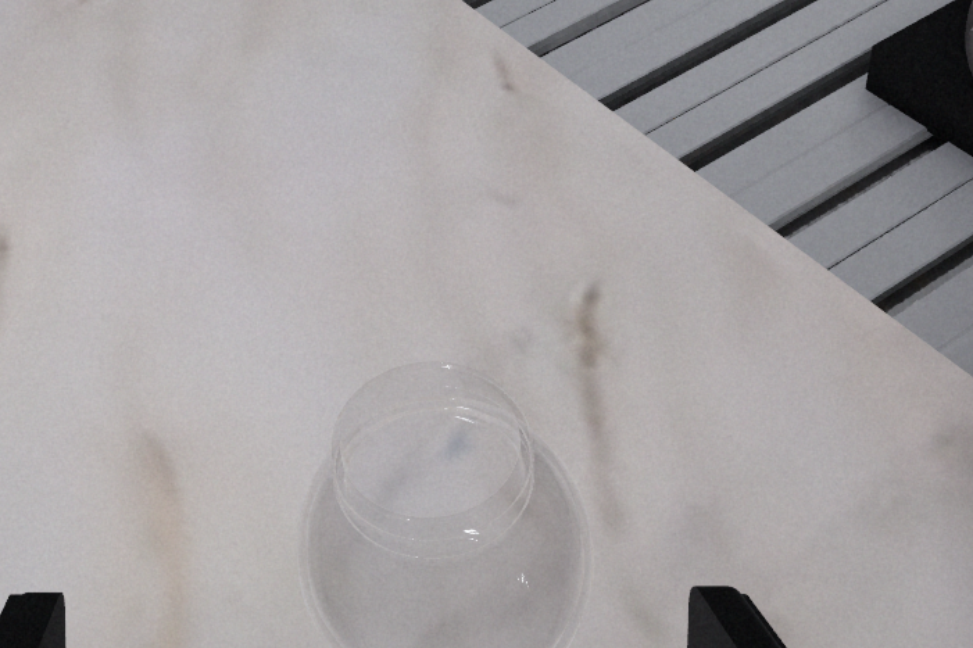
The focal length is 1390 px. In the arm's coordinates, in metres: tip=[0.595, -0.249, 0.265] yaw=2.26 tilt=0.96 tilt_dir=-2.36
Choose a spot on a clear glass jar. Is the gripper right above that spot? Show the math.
Clear glass jar: at (443, 572)
Spot straight below the gripper: below the image
Gap right in the image ≈ 0.008 m
Gap up in the image ≈ 0.068 m
Image right, in the arm's axes = (cos(yaw), sin(yaw)) = (cos(2.26), sin(2.26)) = (-0.636, 0.772)
Image up, in the arm's axes = (-sin(yaw), cos(yaw)) = (-0.772, -0.636)
Move = gap right × image right + gap up × image up = 0.008 × (-0.636, 0.772) + 0.068 × (-0.772, -0.636) = (-0.058, -0.037) m
Target = tip + move = (0.595, -0.249) + (-0.058, -0.037) = (0.537, -0.286) m
Distance to move = √((-0.058)² + (-0.037)²) = 0.069 m
Lined up (within 0.02 m)? 0.069 ≥ 0.02, so no
